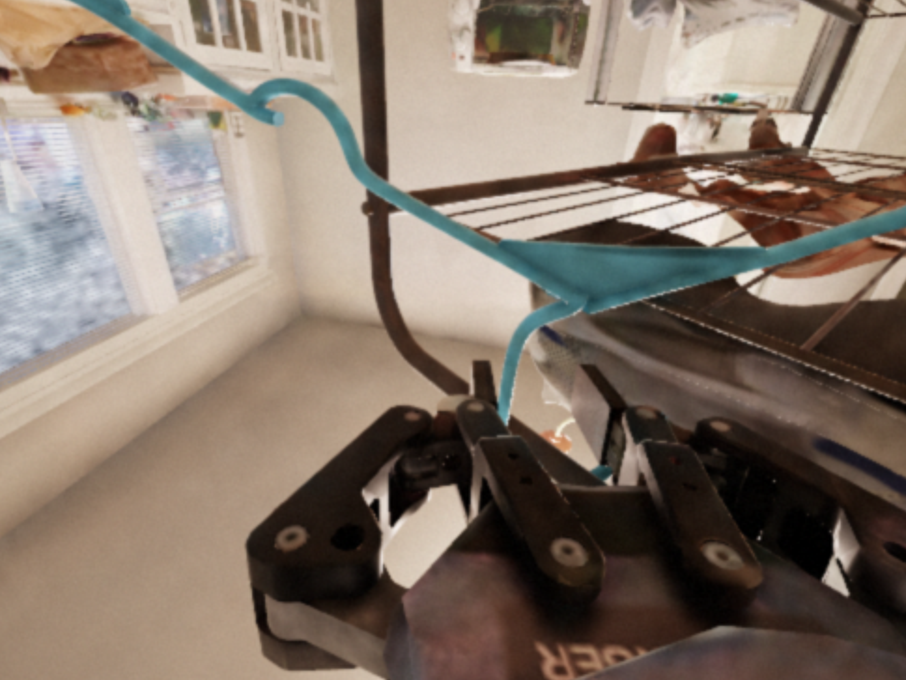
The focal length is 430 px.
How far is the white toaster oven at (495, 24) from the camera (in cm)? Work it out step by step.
Physical size ~ 34.9 cm
Edge pixels: (446, 19), (586, 34)
Size in pixels = sqrt((586 - 446)**2 + (34 - 19)**2) = 141 px
Depth = focal length * physical size / size in pixels = 430 * 34.9 / 141 = 106.4 cm
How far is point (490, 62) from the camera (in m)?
1.109
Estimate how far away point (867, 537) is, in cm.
8.2
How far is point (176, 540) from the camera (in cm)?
166.1
